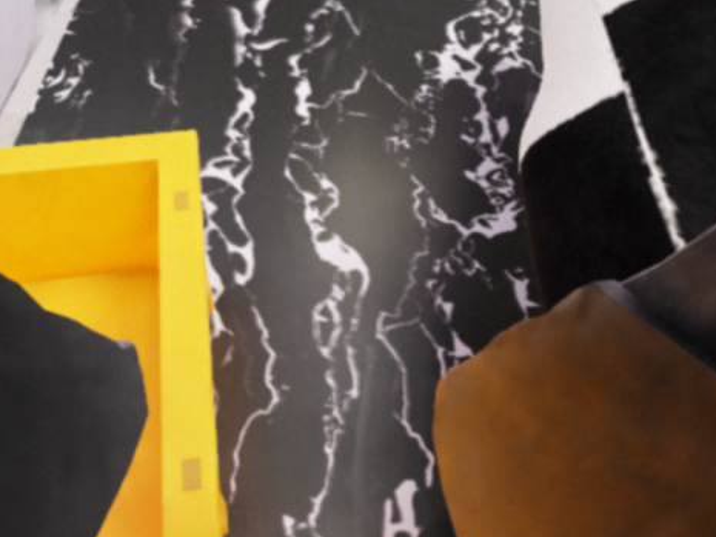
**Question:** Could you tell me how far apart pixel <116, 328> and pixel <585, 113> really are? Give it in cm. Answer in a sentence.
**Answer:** Taking depth into account, pixel <116, 328> and pixel <585, 113> are 19.9 cm apart.

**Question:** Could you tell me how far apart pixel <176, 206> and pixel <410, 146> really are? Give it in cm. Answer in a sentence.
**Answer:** Taking depth into account, pixel <176, 206> and pixel <410, 146> are 16.1 cm apart.

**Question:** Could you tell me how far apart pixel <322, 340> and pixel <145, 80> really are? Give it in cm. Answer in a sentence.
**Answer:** Taking depth into account, pixel <322, 340> and pixel <145, 80> are 19.0 cm apart.

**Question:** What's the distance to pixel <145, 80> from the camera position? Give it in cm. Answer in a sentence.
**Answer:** From the lens, pixel <145, 80> is about 33.0 cm away.

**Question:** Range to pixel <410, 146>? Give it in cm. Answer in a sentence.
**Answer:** The distance from the camera to pixel <410, 146> is 32.2 cm.

